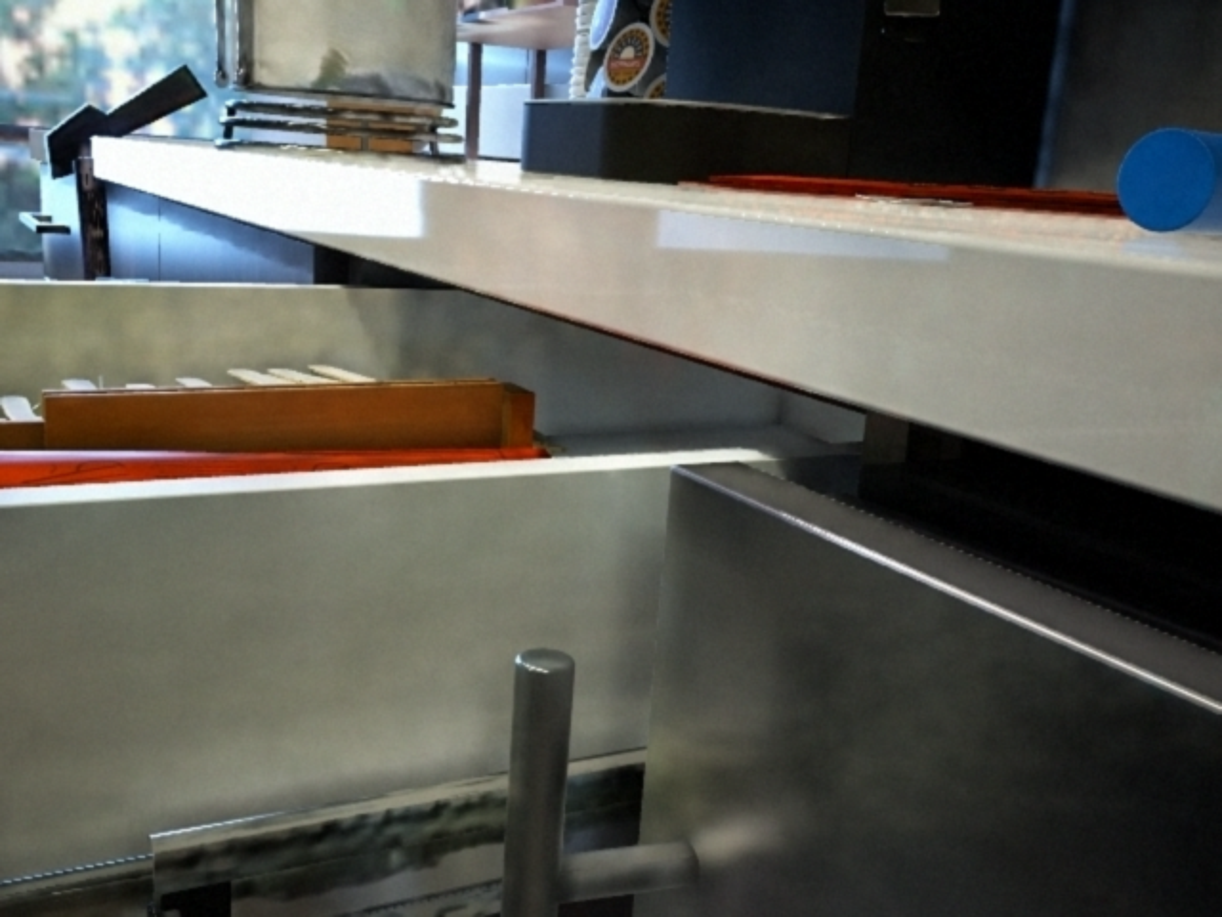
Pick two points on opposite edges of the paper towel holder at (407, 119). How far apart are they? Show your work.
True size ≈ 15.4 cm
Edges: (219, 124), (463, 141)
Size in pixels = √((463 − 219)² + (141 − 124)²) = 245 px
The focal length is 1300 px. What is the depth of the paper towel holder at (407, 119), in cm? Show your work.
Distance from the camera = focal length × true size / size in pixels = 1300 × 15.4 / 245 = 81.7 cm
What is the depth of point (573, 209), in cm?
40.1
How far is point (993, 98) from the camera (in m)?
0.709
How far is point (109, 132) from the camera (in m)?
1.304
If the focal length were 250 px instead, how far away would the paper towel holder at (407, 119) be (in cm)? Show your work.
Distance from the camera = focal length × true size / size in pixels = 250 × 15.4 / 245 = 15.7 cm
